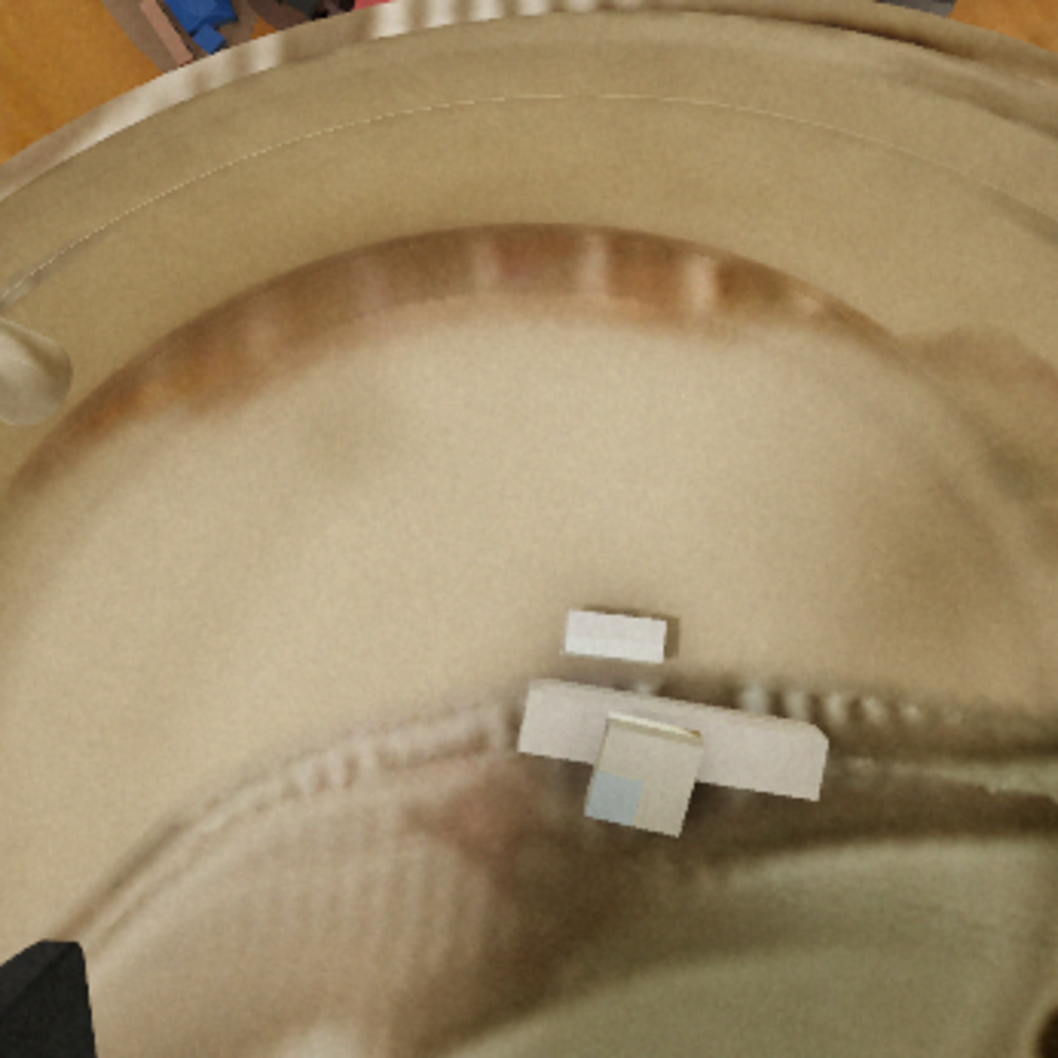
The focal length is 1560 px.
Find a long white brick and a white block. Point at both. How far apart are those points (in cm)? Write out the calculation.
Long white brick: at (799, 747), depth ~ 25.0 cm
White block: at (634, 649), depth ~ 24.0 cm
Difference across the image ~ 3.2 cm
Depth difference = 25.0 - 24.0 = 1.0 cm
Total distance = sqrt(difference across the image**2 + depth difference**2) = sqrt(3.2**2 + 1.0**2) = 3.4 cm
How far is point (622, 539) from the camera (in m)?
0.256
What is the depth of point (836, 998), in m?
0.261
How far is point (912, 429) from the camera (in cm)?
25.7
